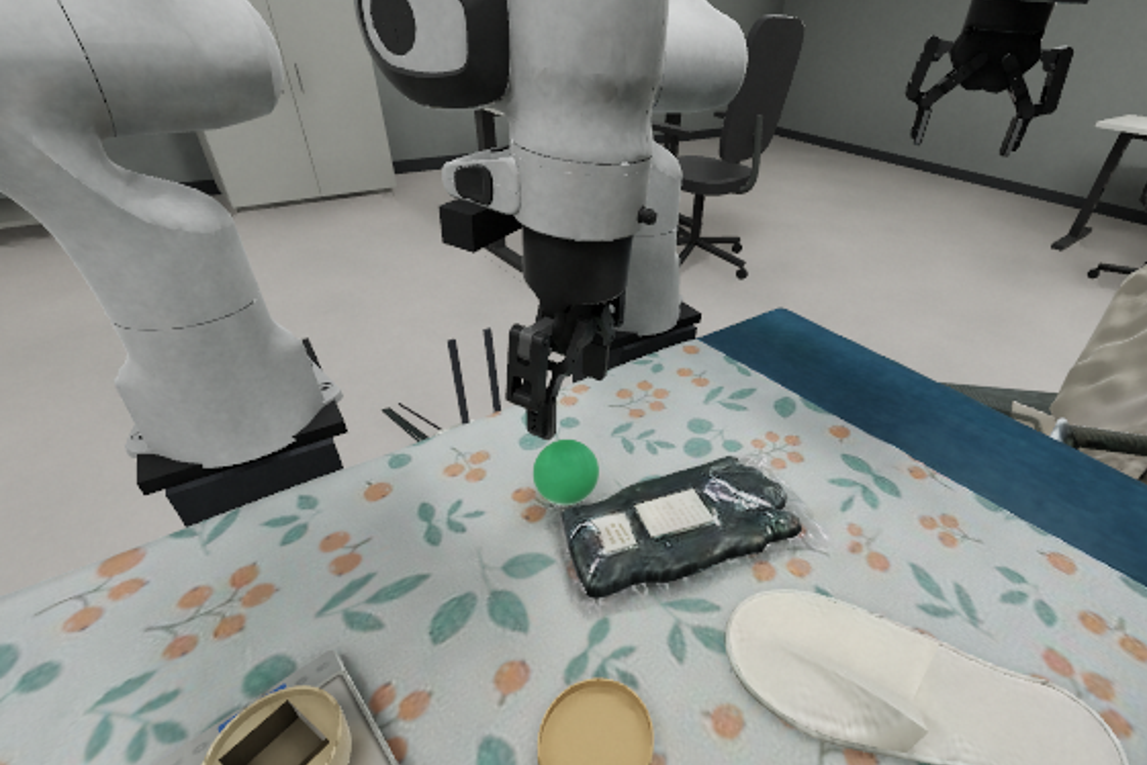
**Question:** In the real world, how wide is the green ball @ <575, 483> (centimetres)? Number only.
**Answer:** 5.8

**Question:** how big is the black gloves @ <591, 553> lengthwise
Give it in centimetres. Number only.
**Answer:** 23.9

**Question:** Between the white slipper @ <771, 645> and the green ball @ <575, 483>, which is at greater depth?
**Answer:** green ball

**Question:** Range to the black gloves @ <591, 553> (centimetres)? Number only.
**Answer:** 45.0

